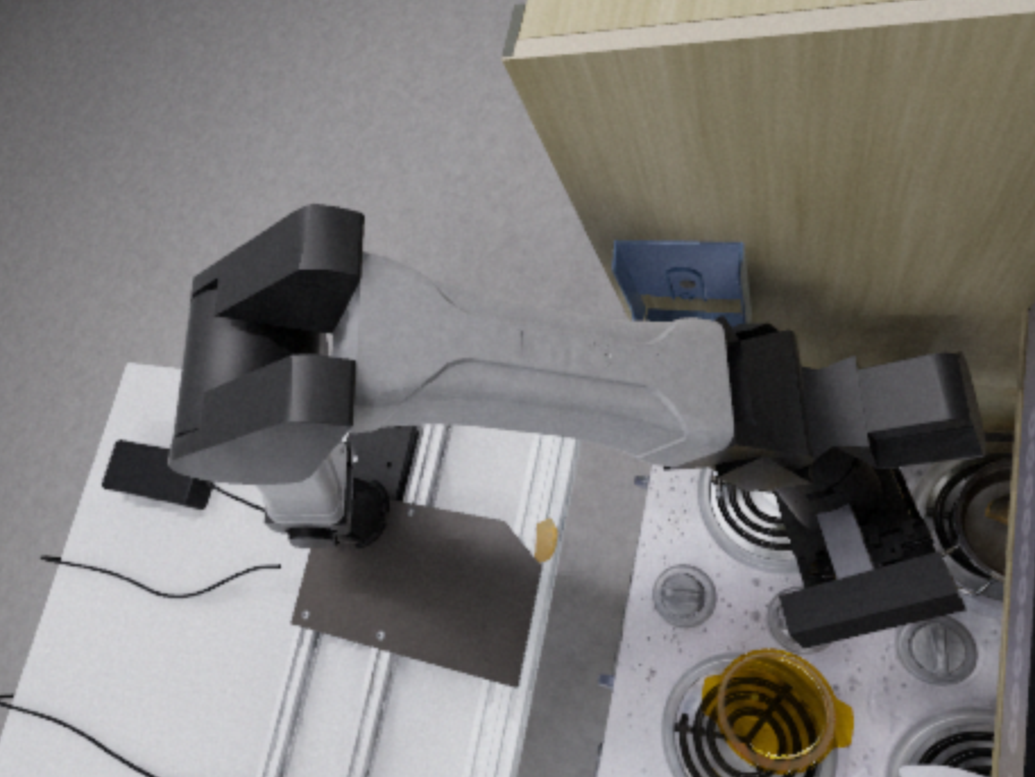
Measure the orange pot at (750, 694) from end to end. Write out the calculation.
True size ≈ 8.7 cm
Endpoints: (731, 747), (824, 675)
Size in the image = sqrt((824 - 731)^2 + (747 - 675)^2) = 118 px
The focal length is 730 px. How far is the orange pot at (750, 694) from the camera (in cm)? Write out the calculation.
Depth = focal length * true size / size in the image = 730 * 8.7 / 118 = 53.8 cm
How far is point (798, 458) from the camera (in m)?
0.367
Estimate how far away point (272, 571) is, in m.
0.740
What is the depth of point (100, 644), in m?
0.795
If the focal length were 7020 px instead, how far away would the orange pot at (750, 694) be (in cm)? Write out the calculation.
Depth = focal length * true size / size in the image = 7020 * 8.7 / 118 = 517.6 cm
